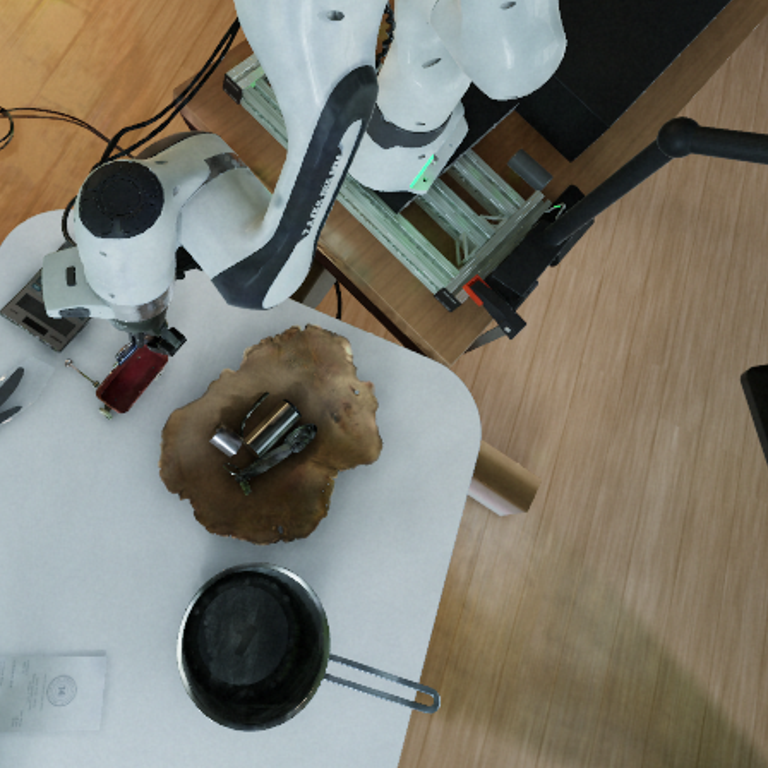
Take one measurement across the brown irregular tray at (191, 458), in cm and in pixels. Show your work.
Real size ≈ 28.7 cm
Edge pixels: (193, 513), (356, 374)
Size in pixels = √((356 − 193)² + (513 − 374)²) = 214 px
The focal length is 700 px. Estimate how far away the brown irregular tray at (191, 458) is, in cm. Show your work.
Distance = focal length × real size ÷ size in pixels = 700 × 28.7 ÷ 214 = 93.9 cm
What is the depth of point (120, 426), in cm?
93.9
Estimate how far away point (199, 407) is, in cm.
93.2
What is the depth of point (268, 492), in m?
0.93
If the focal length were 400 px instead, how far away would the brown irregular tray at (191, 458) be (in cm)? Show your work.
Distance = focal length × real size ÷ size in pixels = 400 × 28.7 ÷ 214 = 53.6 cm
